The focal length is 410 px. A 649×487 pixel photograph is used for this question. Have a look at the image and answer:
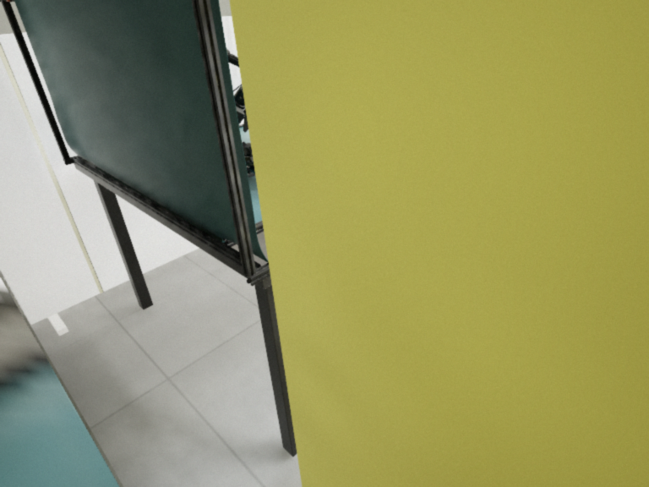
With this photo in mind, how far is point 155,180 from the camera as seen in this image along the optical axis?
109.7 centimetres

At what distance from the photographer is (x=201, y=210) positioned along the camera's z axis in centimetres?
96.8

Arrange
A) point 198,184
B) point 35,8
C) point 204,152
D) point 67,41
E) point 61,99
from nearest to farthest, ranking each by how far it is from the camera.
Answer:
point 204,152, point 198,184, point 67,41, point 35,8, point 61,99

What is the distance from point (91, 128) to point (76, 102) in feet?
0.323

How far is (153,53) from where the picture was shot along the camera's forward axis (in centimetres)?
82.0

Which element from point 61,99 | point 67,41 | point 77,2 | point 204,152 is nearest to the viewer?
point 204,152

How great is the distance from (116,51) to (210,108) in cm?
38.5

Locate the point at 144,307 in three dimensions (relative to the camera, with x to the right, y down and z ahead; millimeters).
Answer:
(-864, 306, 1955)

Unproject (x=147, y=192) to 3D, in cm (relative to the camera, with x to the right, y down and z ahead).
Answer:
(-52.0, -15.0, 120.0)

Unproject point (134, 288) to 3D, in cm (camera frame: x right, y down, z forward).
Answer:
(-88.7, 21.1, 190.9)

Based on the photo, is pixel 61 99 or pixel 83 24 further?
pixel 61 99

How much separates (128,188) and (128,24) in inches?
22.61

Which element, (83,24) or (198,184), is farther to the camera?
(83,24)

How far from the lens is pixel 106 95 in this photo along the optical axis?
3.598ft

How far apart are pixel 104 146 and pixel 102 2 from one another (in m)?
0.503

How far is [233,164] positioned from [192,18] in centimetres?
24.5

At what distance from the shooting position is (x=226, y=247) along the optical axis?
94.5cm

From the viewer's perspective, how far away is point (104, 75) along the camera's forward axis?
105.0cm

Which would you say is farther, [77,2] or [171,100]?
[77,2]

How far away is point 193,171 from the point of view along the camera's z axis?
904 millimetres

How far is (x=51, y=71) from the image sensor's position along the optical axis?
136.8 centimetres

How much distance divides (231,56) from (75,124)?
599mm

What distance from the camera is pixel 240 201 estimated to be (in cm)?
76.2
